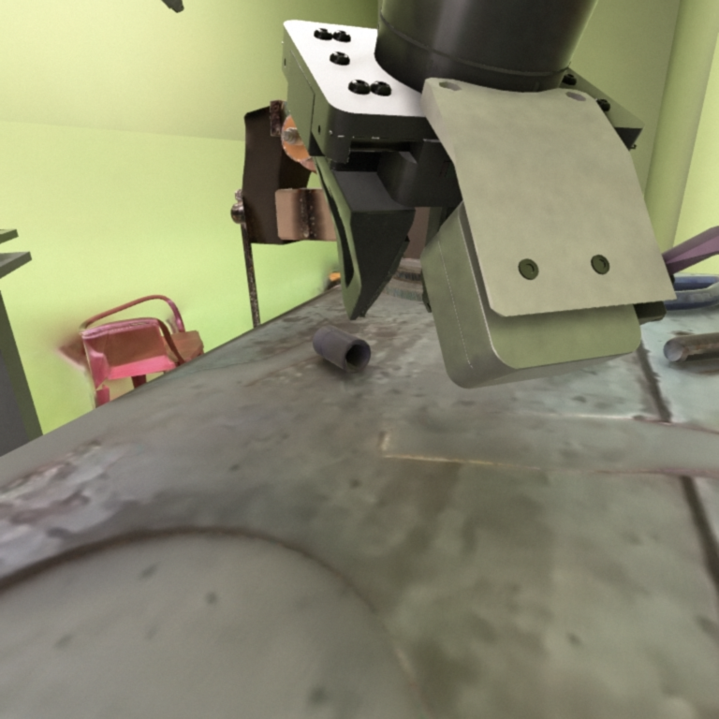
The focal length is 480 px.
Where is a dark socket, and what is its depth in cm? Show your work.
Position in the image: (349, 344)
Edge pixels: (334, 363), (349, 333)
Apparent size = √((349 - 334)² + (363 - 333)²) = 34 px
Physical size ≈ 1.8 cm
Distance from the camera = focal length · physical size / apparent size = 480 · 1.8 / 34 = 25.4 cm
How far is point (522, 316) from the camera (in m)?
0.105
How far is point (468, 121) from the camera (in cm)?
11.4
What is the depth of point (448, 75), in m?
0.126
